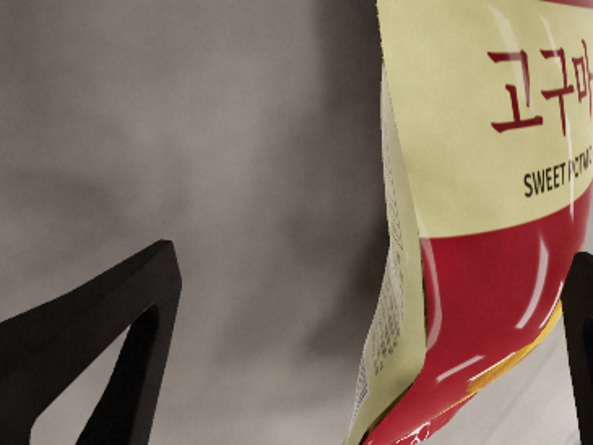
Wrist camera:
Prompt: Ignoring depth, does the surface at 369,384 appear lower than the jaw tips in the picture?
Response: Yes

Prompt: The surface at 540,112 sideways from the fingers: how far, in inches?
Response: 1.7in right

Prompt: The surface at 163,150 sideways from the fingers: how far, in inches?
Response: 1.9in left

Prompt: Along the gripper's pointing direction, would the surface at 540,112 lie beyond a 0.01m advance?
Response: Yes

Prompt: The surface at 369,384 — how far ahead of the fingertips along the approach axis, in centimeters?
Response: 1.7cm

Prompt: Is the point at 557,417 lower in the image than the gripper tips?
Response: Yes

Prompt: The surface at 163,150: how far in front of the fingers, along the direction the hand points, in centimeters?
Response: 1.7cm

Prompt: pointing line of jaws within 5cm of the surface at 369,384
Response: No

